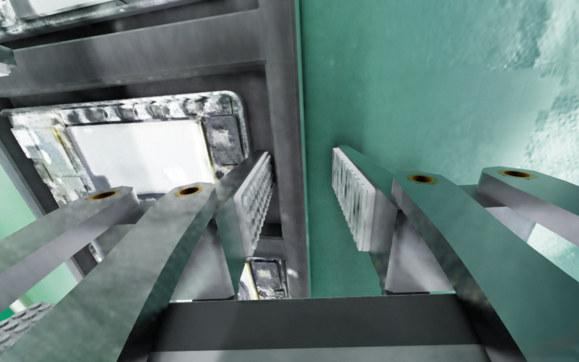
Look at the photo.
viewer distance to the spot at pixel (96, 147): 11.8 cm
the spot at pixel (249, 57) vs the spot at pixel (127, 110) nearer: The spot at pixel (249, 57)
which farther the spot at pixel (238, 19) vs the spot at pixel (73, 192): The spot at pixel (73, 192)
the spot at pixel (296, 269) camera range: 11.3 cm
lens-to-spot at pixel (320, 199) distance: 11.8 cm
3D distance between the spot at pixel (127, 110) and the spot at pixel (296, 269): 12.7 cm
